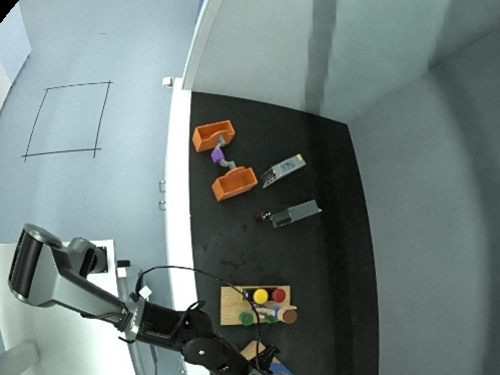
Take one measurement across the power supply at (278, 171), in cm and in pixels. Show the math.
Actual span ≈ 14.4 cm
Endpoints: (262, 180), (302, 159)
Span in the image = √((302 - 262)² + (180 - 159)²) = 45 px
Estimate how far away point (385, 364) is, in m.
0.800
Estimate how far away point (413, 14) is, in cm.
36.0
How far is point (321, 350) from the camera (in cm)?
71.2
